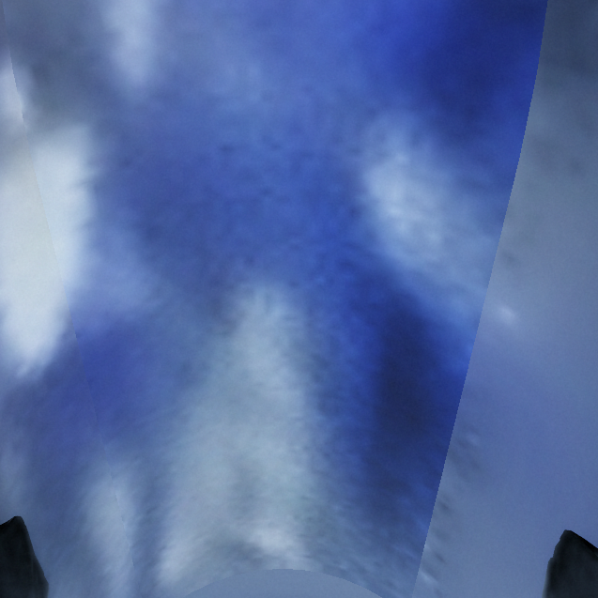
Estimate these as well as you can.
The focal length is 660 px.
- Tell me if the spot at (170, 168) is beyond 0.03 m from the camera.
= yes
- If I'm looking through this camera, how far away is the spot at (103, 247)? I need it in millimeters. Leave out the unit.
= 72
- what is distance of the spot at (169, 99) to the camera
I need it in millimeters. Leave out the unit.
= 66
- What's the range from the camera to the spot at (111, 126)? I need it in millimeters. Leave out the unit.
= 65
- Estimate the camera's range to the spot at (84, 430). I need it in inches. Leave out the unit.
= 3.3
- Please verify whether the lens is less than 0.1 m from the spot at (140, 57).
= yes
